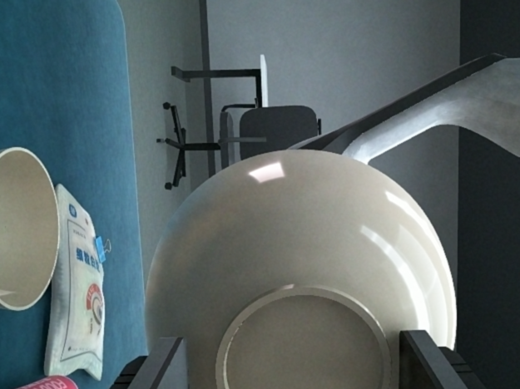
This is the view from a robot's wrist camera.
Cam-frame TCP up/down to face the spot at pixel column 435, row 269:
up
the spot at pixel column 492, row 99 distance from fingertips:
0.356 m
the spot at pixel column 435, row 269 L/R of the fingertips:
right
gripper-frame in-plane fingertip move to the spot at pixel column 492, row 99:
0.173 m to the right, then 0.091 m up
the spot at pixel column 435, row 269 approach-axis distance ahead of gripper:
0.019 m
